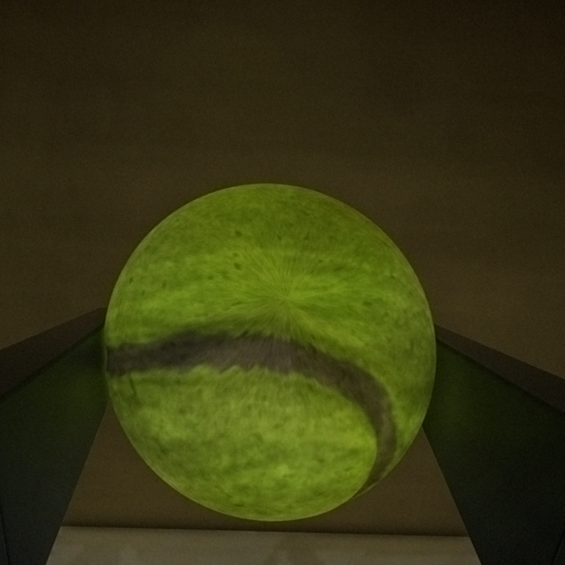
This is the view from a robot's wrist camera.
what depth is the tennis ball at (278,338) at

about 7 cm

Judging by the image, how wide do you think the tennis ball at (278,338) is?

about 5 cm

